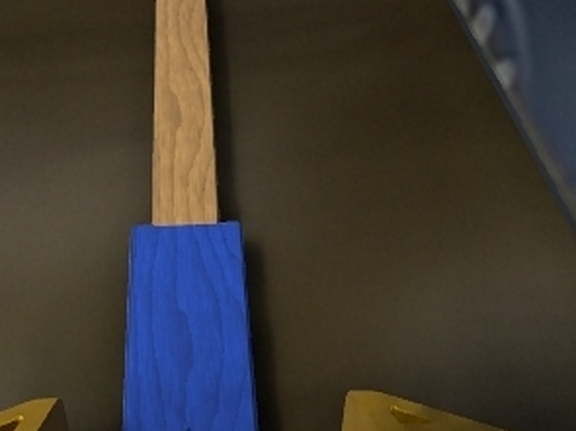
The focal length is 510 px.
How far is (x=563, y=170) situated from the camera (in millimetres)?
143

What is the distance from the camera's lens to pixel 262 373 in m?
0.114

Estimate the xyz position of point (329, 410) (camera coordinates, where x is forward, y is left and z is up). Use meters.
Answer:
(0.112, -0.008, -0.042)

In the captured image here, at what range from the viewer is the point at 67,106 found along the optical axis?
0.487 feet

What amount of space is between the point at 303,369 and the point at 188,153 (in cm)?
5.9

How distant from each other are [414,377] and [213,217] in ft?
0.186

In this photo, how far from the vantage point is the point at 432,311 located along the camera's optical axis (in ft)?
0.421

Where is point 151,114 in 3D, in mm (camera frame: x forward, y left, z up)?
(151, 42, 30)

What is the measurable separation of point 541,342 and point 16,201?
133mm

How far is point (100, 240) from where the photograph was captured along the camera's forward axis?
125mm

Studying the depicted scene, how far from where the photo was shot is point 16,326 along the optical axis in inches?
4.32

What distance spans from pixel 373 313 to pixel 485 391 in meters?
0.027

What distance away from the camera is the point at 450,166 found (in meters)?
0.153

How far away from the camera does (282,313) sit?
122 mm

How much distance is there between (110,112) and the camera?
0.489 feet

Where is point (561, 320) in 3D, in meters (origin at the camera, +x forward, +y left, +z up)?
(0.132, -0.059, -0.025)
